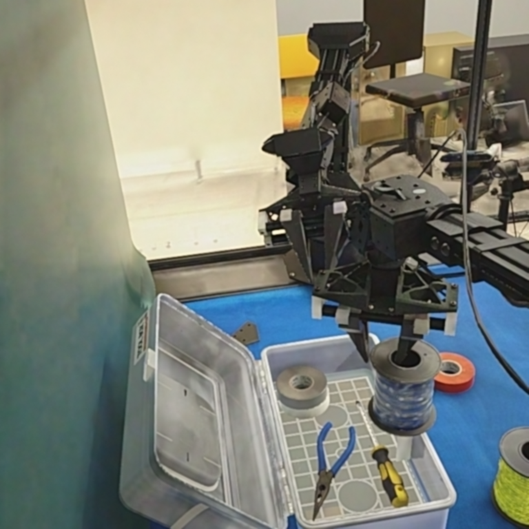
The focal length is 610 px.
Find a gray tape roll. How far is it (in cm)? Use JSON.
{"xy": [311, 374], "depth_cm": 90.1}
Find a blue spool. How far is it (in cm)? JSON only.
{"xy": [403, 397], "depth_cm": 68.6}
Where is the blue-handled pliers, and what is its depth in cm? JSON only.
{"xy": [326, 481], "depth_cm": 76.5}
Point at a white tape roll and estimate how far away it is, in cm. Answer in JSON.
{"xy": [305, 415], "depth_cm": 87.0}
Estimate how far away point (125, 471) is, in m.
0.61
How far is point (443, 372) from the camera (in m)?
0.95
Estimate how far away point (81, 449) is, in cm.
64.3
